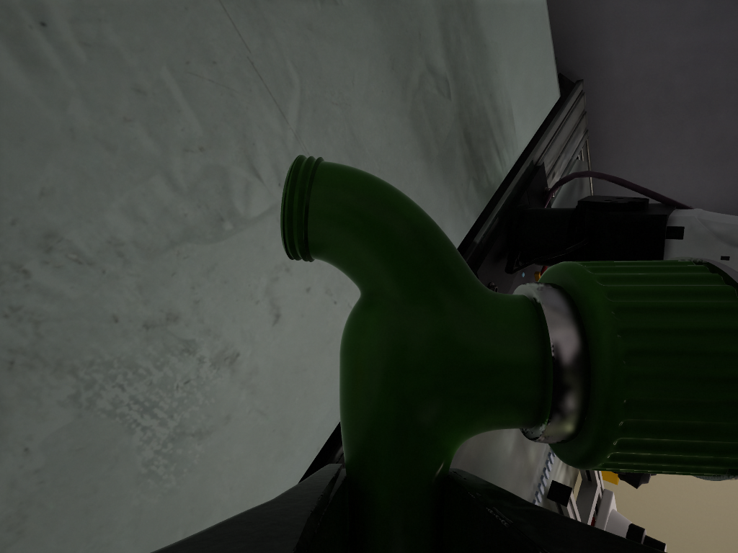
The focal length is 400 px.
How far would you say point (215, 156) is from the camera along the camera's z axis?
201 millimetres

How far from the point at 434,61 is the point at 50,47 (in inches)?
10.42

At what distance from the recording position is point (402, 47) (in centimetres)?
29.8

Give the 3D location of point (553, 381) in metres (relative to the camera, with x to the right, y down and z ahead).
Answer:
(0.029, 0.016, 0.063)

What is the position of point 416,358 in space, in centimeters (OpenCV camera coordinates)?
(0.8, 1.4, 6.7)

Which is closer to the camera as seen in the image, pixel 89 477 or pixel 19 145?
pixel 19 145

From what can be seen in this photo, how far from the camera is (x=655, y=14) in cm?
50.1

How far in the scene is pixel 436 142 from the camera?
1.119 feet

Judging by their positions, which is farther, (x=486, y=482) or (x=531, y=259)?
(x=531, y=259)

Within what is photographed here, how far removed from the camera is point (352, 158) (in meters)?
0.270

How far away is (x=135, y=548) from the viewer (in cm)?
18.9

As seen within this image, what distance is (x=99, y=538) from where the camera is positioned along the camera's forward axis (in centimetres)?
17.7

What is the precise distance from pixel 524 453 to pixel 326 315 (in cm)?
43.8

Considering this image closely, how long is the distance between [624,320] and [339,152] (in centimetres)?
22.7

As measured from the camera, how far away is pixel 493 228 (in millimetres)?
418

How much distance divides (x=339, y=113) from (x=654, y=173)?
595 mm

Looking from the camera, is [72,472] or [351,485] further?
[72,472]
